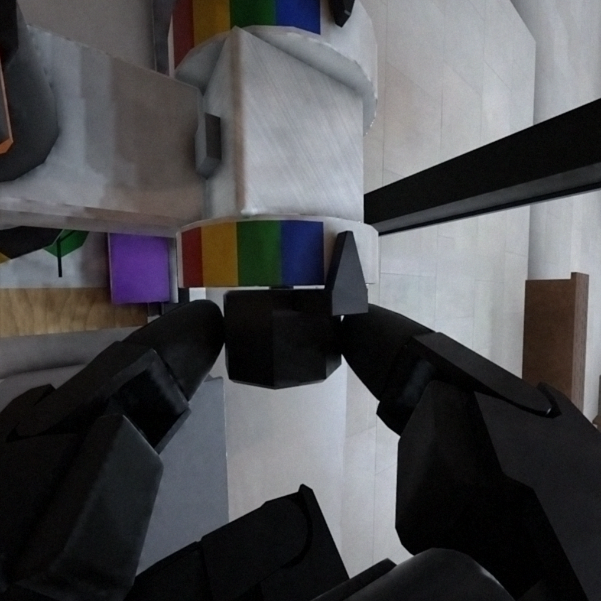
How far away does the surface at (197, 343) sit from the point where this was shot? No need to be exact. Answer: Approximately 8 centimeters
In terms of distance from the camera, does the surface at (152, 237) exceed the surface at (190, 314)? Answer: Yes
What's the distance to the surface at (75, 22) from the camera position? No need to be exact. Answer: Approximately 20 centimeters
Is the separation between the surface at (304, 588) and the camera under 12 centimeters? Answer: Yes
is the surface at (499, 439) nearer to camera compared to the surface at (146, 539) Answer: Yes
